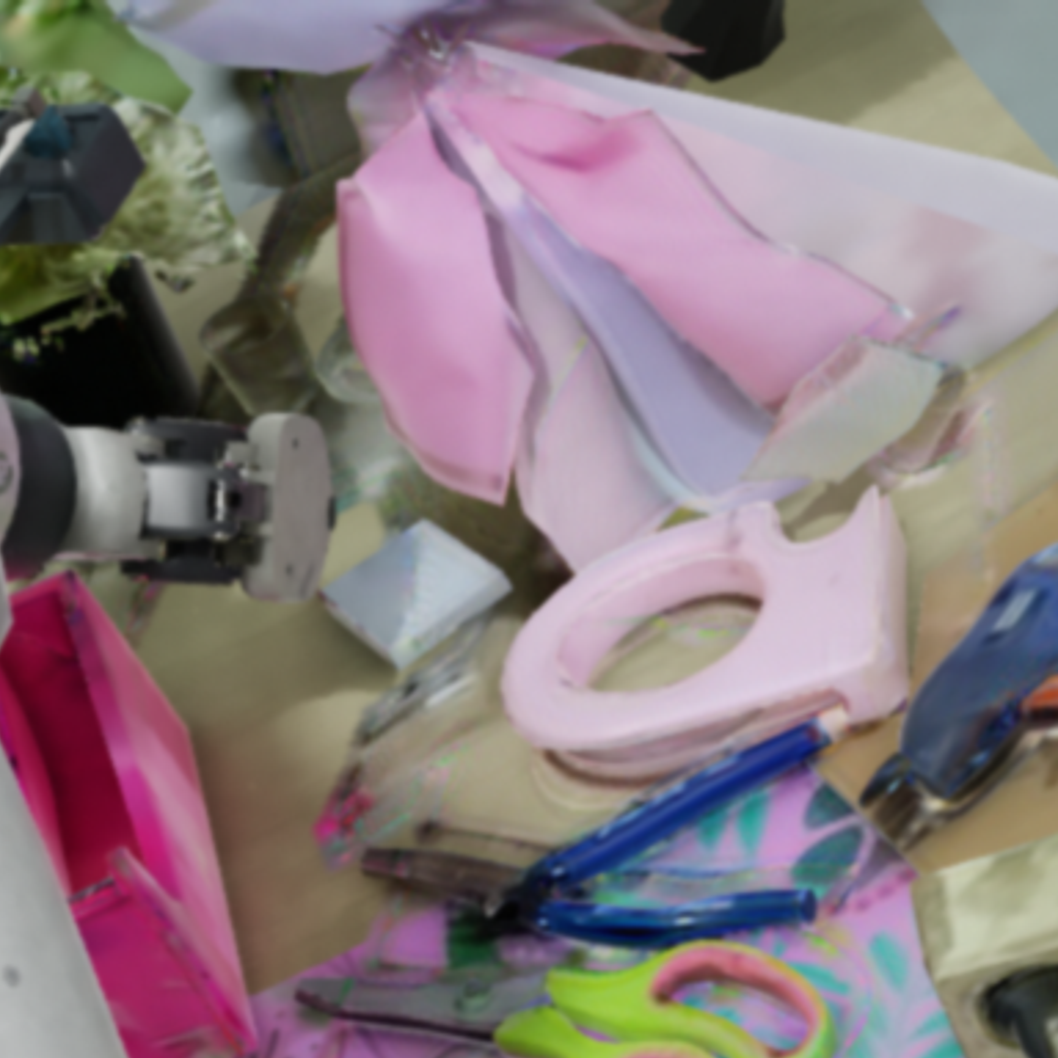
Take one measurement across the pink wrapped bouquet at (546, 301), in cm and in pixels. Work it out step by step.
Physical size ≈ 16.5 cm
Edge pixels: (473, 495), (650, 27)
Size in the image = √((650 − 473)² + (495 − 27)²) = 500 px
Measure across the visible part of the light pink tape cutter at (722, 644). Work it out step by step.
Physical size ≈ 13.7 cm
Edge pixels: (504, 711), (906, 589)
Size in the image = √((906 − 504)² + (711 − 589)²) = 420 px
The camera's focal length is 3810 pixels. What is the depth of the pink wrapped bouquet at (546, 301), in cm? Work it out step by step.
Depth = focal length × physical size / size in the image = 3810 × 16.5 / 500 = 125.7 cm
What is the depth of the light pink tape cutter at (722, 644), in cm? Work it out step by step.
Depth = focal length × physical size / size in the image = 3810 × 13.7 / 420 = 124.3 cm
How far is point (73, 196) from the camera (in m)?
1.148
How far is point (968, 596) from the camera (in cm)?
123.4
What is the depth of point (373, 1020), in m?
1.209
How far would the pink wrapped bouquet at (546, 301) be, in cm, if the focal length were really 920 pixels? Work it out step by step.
Depth = focal length × physical size / size in the image = 920 × 16.5 / 500 = 30.4 cm
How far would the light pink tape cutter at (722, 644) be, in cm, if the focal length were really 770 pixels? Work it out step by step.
Depth = focal length × physical size / size in the image = 770 × 13.7 / 420 = 25.1 cm
